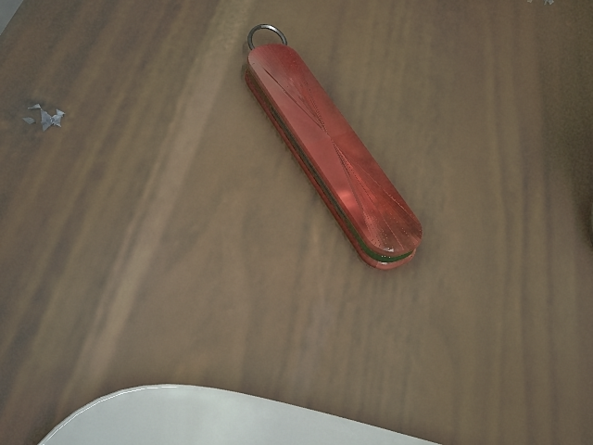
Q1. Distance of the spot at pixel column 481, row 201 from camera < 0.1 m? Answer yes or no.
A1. no

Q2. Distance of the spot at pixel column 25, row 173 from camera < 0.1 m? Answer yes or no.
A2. no

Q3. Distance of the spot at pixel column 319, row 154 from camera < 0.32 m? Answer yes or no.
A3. yes

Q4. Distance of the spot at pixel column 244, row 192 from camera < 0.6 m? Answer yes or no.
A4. yes

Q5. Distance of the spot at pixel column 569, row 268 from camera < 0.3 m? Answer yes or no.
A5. yes

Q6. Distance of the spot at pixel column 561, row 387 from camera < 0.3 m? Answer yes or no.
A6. yes

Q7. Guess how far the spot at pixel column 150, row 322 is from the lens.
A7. 0.206 m

